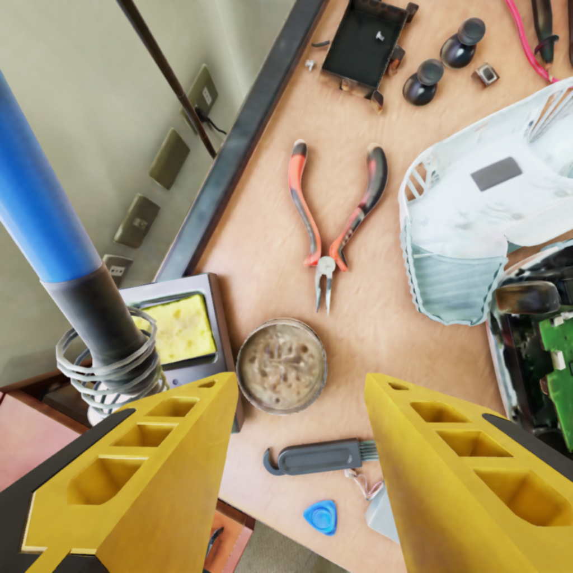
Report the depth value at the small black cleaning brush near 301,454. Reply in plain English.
6.5 inches from the camera.

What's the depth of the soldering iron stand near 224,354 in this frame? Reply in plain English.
6.2 inches or so.

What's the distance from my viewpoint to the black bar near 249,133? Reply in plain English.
Maybe 6.6 inches.

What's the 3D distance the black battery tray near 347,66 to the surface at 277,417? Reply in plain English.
10.9 inches or so.

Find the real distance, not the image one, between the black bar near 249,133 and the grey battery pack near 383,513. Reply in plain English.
Straight line: 11.4 inches.

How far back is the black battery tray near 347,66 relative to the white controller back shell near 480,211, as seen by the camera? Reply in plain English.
1.1 inches farther.

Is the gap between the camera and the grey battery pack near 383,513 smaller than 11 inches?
Yes.

